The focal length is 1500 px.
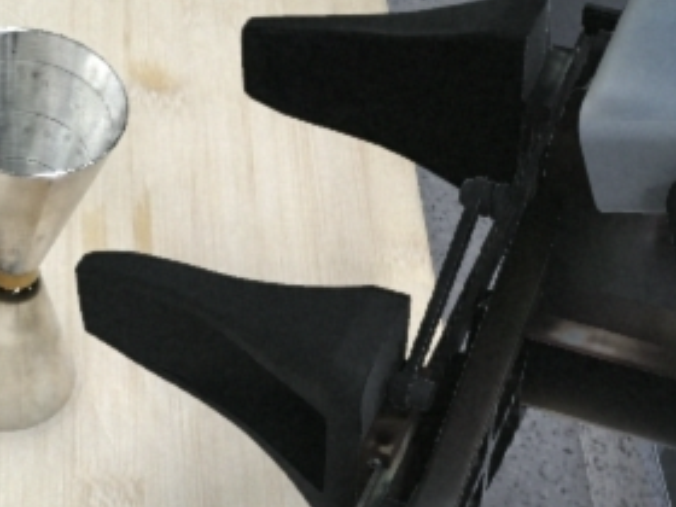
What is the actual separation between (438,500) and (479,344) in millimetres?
32

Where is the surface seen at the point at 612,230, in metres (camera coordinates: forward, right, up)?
(0.281, 0.051, 0.004)

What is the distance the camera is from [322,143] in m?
0.517

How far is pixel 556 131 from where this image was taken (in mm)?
281

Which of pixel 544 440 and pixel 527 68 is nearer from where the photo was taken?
pixel 527 68

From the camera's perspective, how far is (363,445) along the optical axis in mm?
273

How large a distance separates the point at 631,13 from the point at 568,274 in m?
0.060

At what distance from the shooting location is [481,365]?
27.5 cm

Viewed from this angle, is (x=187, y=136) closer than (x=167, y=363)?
No

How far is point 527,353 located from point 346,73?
93 mm

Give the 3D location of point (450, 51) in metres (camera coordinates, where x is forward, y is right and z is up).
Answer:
(0.338, 0.025, 0.045)

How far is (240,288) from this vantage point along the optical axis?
0.290m

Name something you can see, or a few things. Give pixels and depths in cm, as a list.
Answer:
- silver metal jigger [47,114]: 37.3 cm

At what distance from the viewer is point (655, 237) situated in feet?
0.916

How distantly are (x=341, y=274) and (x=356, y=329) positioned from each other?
21.2cm

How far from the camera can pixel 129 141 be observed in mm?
498

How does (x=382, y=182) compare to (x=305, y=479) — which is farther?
(x=382, y=182)

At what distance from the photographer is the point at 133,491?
41.7cm
